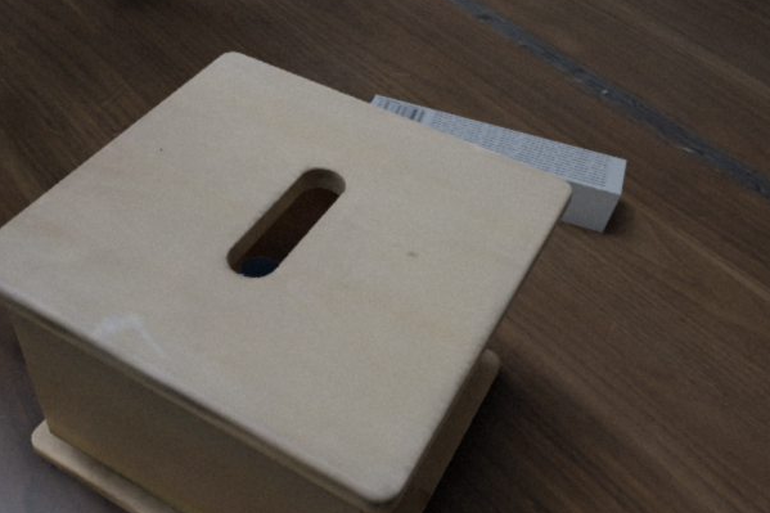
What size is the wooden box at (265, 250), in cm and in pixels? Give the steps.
True size ≈ 18.0 cm
Endpoints: (126, 510), (349, 96)
Size in the image = √((349 − 126)² + (510 − 96)²) = 470 px
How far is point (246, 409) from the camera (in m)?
0.211
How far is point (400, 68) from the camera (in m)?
0.523
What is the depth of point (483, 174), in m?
0.280
